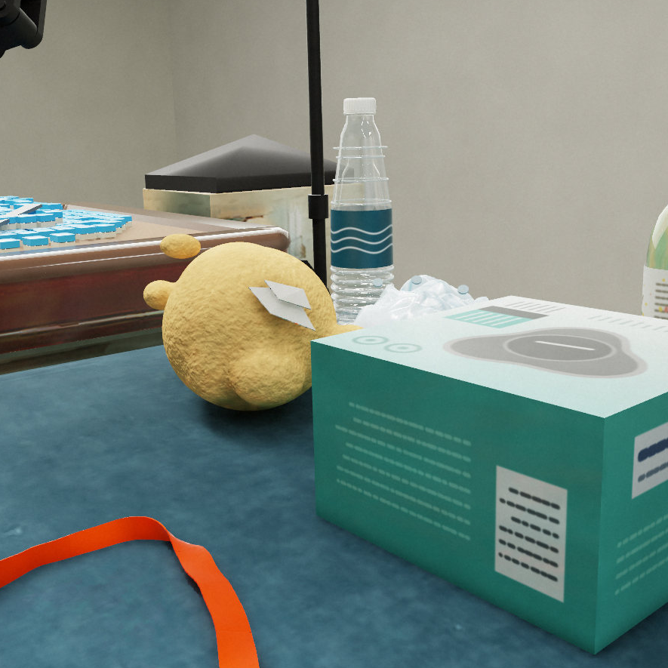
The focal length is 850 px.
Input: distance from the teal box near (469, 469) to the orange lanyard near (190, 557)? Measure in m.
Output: 0.138
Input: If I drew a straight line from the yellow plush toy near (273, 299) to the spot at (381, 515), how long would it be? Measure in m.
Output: 0.195
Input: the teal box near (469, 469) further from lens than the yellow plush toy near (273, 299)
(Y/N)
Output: N
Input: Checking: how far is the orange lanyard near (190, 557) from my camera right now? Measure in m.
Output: 0.398
